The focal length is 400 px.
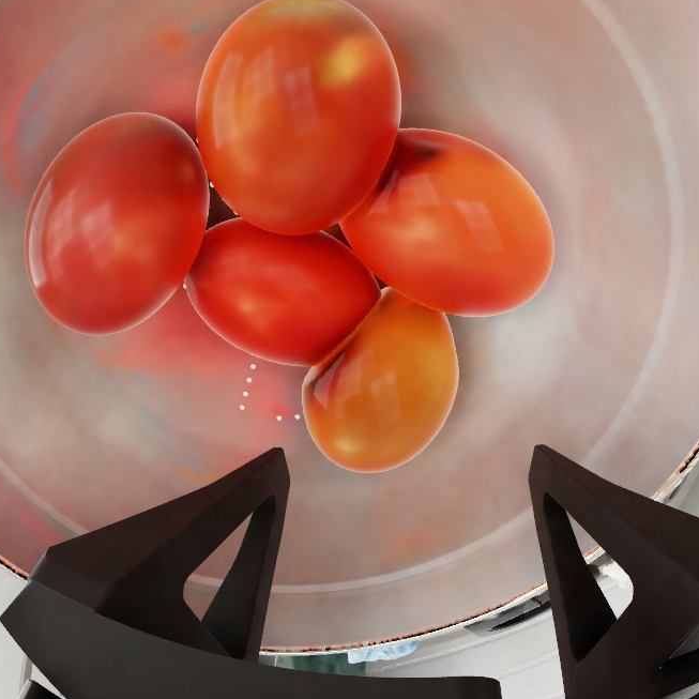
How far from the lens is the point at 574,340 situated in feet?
0.429

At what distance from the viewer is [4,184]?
8.4cm

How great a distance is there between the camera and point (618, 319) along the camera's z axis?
107mm

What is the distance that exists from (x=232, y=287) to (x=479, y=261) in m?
0.075

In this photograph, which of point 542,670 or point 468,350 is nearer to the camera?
point 468,350

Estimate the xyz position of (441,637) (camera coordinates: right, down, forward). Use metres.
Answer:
(0.167, 0.590, 0.644)

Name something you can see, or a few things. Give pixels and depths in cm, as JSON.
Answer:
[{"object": "tomato", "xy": [453, 238], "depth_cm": 9.8}]

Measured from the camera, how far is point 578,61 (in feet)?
0.203

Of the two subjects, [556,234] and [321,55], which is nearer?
[321,55]

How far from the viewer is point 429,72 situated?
102 millimetres

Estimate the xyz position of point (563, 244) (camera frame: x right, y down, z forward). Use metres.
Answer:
(0.075, -0.037, 0.122)

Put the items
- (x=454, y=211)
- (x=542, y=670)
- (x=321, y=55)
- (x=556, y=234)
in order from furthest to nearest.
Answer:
(x=542, y=670)
(x=556, y=234)
(x=454, y=211)
(x=321, y=55)

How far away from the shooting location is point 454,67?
0.097 metres

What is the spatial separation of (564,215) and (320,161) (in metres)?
0.087

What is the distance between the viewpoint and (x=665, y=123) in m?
0.054

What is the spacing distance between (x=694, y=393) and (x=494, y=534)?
3.75 inches

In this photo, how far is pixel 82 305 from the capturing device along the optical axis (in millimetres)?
92

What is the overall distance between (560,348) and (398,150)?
0.097 metres
